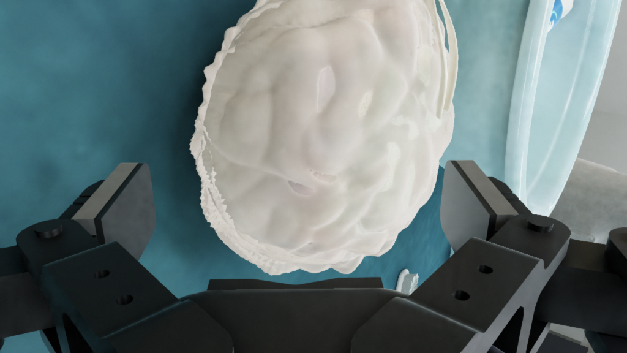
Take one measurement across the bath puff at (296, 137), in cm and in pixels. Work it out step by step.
Physical size: about 9.6 cm
Endpoints: (192, 137), (451, 137)
Size in pixels = 451 - 192 = 259 px
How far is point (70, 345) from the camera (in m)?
0.087
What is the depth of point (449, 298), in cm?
7.6
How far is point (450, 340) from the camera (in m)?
0.064
